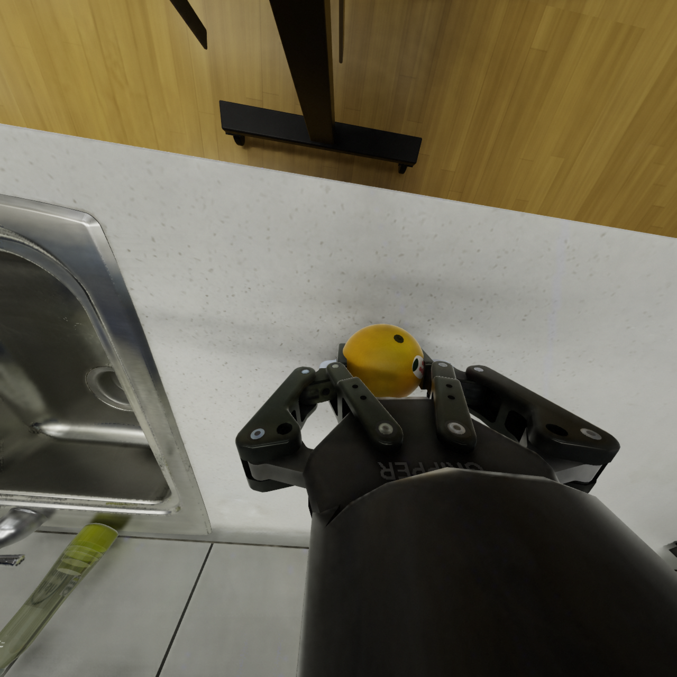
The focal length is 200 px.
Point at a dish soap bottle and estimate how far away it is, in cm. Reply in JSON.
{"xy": [54, 593], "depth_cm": 30.0}
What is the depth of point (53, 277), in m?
0.29
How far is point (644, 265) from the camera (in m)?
0.16
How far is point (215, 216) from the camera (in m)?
0.14
